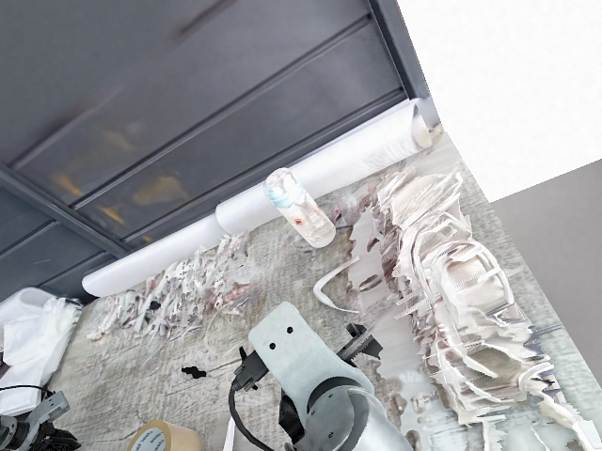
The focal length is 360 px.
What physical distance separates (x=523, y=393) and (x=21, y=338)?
1.311 metres

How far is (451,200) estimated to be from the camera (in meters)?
0.519

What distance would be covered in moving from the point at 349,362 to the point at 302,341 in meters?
0.058

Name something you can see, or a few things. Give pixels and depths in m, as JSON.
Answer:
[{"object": "white roll", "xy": [340, 156], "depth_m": 0.767}, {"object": "small bottle", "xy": [314, 225], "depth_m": 0.719}]

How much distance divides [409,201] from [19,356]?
1.217 m

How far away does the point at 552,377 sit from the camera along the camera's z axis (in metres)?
0.418

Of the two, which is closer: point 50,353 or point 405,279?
point 405,279

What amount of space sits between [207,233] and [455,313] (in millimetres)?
635

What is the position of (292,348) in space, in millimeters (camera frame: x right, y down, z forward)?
(-7, 100, 295)

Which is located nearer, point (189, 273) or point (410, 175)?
point (410, 175)

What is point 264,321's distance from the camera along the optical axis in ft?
1.015

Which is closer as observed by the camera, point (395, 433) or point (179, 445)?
point (395, 433)

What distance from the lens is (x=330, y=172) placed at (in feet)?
2.570

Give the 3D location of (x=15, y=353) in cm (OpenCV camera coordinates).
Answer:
(-86.5, 38.9, 110.0)

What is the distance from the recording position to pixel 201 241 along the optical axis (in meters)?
0.931

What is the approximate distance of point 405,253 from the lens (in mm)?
510

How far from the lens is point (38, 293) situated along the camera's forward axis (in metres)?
1.149

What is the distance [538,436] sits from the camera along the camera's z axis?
0.401m
